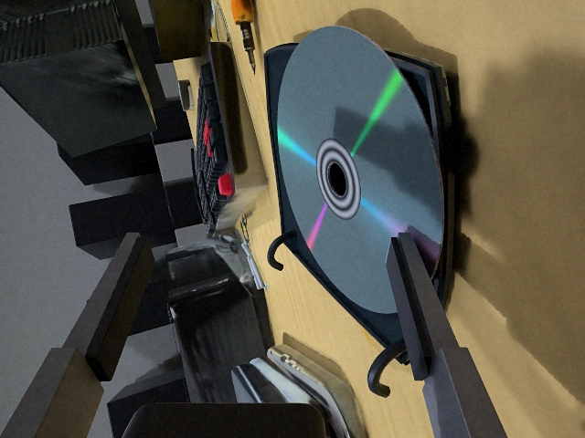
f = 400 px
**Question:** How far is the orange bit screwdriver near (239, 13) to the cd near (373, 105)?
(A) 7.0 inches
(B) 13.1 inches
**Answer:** A

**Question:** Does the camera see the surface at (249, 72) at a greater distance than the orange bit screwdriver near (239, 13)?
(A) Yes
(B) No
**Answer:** A

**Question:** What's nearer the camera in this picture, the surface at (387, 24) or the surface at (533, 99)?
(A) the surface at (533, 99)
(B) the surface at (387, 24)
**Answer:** A

